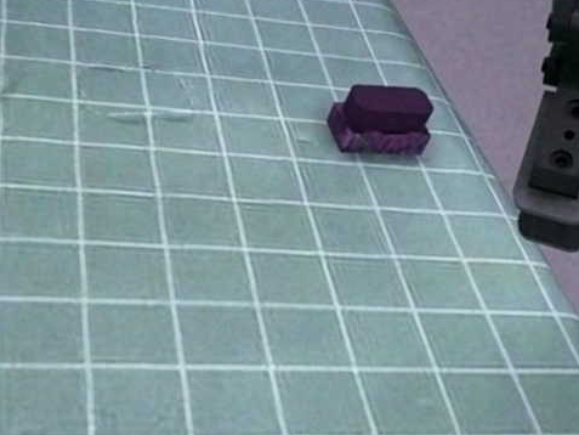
I want to know how far the point at [359, 102] is from the camera. Answer in cm. Reply in plain English.
I'd say 56.5cm.
How far from the camera would you say the purple block at pixel [387, 116] is, in cm? Reply in plain English.
Close to 57.2cm.
Please determine how far apart the purple block at pixel [387, 116] and the point at [562, 95] are. Answer in cm. Reply in plain English.
approx 31.3cm
which one is more distant the point at [410, 114] or the point at [562, 95]
Reply in plain English.
It would be the point at [410, 114].
i need the depth for the point at [577, 112]
Answer in cm. Reply in plain English.
26.5cm from the camera.
How long would a straight line from the point at [410, 114] to the point at [532, 232] be, in cm? Reply in plain English.
Roughly 28.9cm in a straight line.
Looking at this photo, what's the depth of the point at [528, 205], in cm? Reply in plain English.
Approximately 26.3cm.
Estimate depth: the point at [532, 232]. Answer in cm. Reply in plain English.
Maybe 29.8cm.
